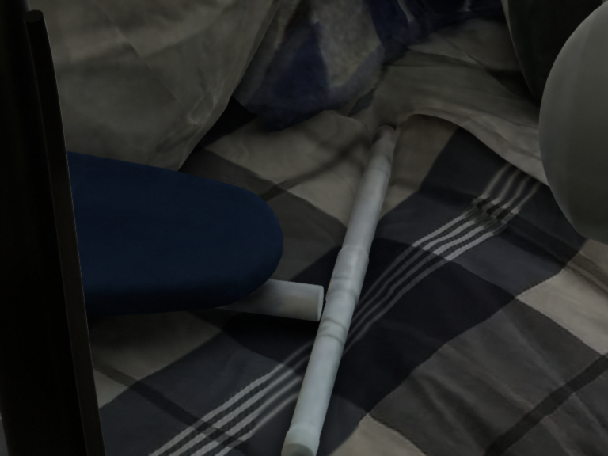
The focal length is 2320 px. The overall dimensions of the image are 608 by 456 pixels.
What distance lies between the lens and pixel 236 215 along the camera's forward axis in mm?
1562

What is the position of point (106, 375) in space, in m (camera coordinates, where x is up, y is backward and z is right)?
(-0.096, -1.505, -0.128)

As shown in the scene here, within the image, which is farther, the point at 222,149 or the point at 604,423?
the point at 222,149

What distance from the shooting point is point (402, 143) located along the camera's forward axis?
1.71 meters

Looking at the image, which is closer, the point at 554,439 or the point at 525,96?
the point at 554,439

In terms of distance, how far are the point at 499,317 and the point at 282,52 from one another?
12.45 inches

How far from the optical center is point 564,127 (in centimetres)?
85.8

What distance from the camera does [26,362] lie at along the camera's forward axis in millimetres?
742

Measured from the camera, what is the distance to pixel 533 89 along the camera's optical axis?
171.4 cm

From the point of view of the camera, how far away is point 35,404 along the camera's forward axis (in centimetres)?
75.1

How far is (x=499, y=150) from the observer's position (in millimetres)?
1654

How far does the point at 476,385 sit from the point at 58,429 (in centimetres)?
73.0

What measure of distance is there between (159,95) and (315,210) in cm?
13.9

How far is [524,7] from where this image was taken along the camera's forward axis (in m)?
1.70

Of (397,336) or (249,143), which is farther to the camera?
(249,143)

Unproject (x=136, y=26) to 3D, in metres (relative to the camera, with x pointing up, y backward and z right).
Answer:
(0.143, -1.651, -0.119)

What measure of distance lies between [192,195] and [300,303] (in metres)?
0.12
